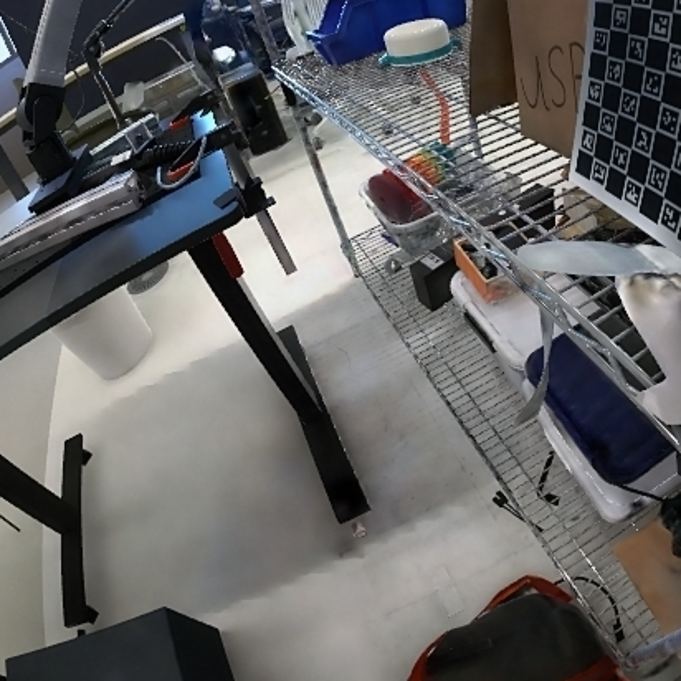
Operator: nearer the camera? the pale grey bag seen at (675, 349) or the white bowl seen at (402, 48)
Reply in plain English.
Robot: The pale grey bag is closest.
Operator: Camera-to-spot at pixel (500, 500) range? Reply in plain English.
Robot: I'd estimate 937 millimeters.
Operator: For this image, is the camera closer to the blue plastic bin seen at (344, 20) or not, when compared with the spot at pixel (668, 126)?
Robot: No
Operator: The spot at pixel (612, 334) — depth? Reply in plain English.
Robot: Close to 705 millimeters.
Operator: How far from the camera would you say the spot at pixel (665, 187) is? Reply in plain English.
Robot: It's 256 millimeters away.
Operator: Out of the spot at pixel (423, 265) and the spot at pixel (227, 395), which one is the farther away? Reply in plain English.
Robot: The spot at pixel (227, 395), by depth.
